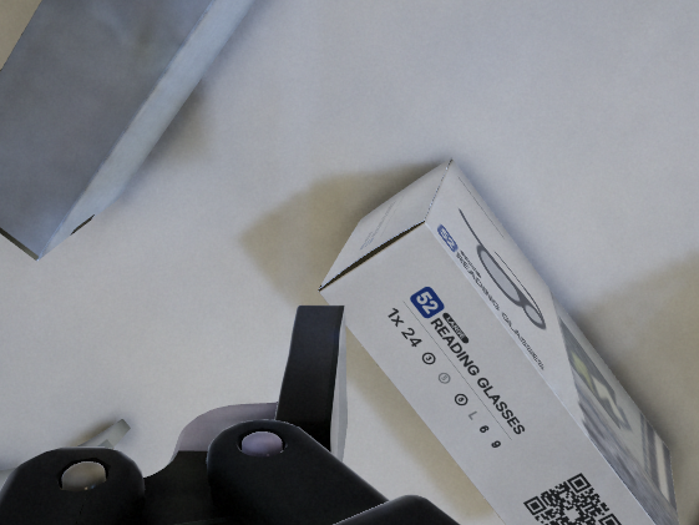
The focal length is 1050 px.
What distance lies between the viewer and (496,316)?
1.277 ft

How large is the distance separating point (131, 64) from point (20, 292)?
0.19 m

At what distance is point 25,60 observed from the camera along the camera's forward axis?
39.5 centimetres

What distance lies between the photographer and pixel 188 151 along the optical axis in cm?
48.1

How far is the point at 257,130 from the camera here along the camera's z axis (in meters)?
0.47

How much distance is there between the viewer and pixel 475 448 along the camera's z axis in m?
0.41

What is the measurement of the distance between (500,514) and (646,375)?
0.334 ft

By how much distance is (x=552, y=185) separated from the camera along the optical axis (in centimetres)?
44.7

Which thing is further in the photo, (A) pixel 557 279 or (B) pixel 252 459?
(A) pixel 557 279

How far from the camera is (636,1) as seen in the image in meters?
0.41

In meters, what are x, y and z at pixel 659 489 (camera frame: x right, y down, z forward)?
(0.131, 0.096, 0.436)

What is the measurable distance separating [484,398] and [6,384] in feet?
0.91

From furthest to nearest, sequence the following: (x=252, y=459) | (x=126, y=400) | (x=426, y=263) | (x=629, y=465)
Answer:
(x=126, y=400)
(x=629, y=465)
(x=426, y=263)
(x=252, y=459)

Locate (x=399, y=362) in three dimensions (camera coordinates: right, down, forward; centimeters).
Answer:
(1.9, 3.9, 40.7)

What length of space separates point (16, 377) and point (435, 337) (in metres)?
0.26

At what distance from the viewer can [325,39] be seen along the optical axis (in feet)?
1.46

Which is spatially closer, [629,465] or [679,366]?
[629,465]
